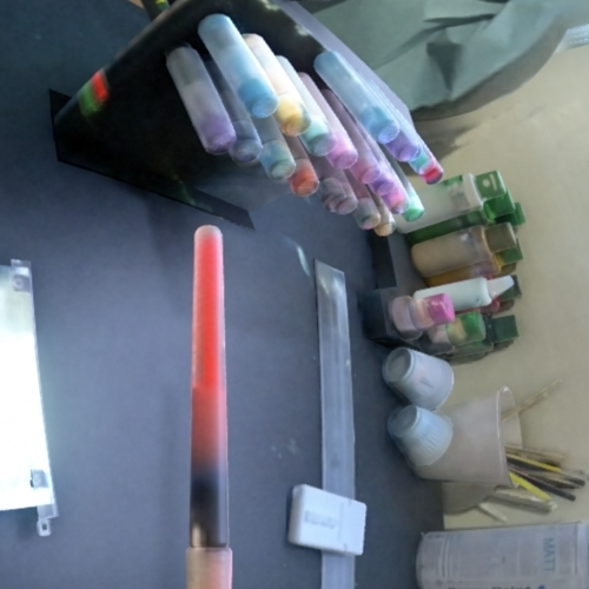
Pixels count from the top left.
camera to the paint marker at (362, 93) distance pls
19.2 centimeters

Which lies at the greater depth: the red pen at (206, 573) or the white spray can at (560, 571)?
the white spray can

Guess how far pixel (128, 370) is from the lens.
22.1 centimeters

